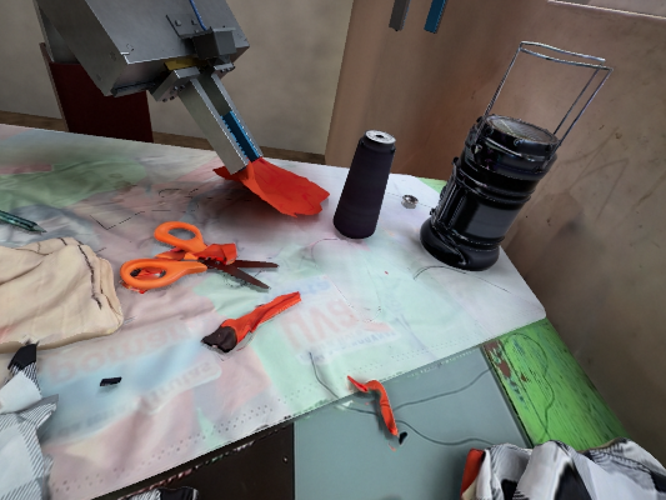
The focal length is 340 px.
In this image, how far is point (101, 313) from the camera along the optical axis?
0.243m

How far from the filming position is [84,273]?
0.862ft

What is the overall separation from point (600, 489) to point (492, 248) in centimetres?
23.3

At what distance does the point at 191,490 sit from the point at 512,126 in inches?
15.18

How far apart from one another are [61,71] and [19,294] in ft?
1.566

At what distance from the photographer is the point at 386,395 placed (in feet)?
0.815

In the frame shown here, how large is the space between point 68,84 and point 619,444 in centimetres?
79.4

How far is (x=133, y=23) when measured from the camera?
0.778 feet

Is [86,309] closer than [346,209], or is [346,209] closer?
[86,309]

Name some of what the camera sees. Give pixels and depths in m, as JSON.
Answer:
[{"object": "black camping lantern", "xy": [481, 224], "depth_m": 0.357}, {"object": "black thread spool", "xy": [351, 208], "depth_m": 0.366}, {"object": "curled orange snippet", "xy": [390, 424], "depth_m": 0.231}, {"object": "orange scissors", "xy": [234, 269], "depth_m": 0.312}]

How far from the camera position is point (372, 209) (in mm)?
367

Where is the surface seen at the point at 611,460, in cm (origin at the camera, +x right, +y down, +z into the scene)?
(16.5, 12.5, 20.9)

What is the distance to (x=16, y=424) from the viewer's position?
183 millimetres

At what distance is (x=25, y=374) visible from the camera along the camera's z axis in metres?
0.208

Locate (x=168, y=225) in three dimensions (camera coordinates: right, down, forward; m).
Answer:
(-0.165, -0.024, 0.337)

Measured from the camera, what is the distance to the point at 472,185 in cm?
34.4

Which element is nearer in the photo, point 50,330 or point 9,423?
point 9,423

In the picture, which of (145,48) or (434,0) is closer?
(145,48)
